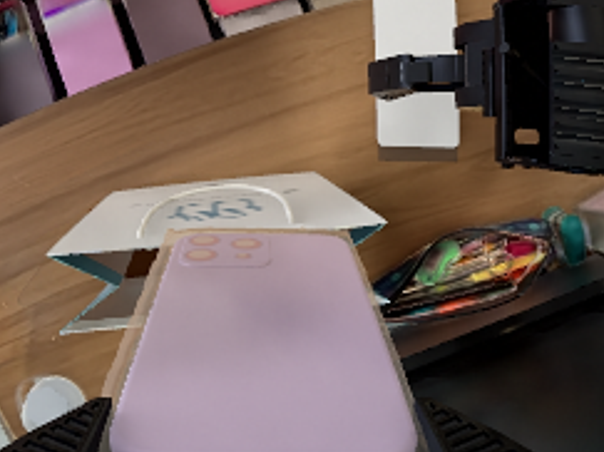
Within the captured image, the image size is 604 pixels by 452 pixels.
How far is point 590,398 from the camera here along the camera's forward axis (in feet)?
1.384

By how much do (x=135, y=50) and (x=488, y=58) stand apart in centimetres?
44.5

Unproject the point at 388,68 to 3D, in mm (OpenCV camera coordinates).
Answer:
(63, -114, 431)

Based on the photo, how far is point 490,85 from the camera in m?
0.349

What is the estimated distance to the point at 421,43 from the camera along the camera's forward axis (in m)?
0.558

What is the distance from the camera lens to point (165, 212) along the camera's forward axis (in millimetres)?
399

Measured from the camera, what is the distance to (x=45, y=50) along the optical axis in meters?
0.648

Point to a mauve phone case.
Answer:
(157, 33)

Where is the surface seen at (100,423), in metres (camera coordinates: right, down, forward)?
(-0.049, 0.048, 0.138)

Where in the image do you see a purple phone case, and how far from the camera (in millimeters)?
[294, 406], 155 millimeters

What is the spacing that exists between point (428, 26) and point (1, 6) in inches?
18.17

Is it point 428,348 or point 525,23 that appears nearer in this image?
point 525,23

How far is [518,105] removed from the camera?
1.159ft

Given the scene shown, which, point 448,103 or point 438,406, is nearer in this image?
point 438,406

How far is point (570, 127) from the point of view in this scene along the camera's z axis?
0.270 m

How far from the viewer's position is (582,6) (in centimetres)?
25.9

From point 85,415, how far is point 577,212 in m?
0.566

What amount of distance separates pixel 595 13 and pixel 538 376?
325 mm

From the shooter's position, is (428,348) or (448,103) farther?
(448,103)
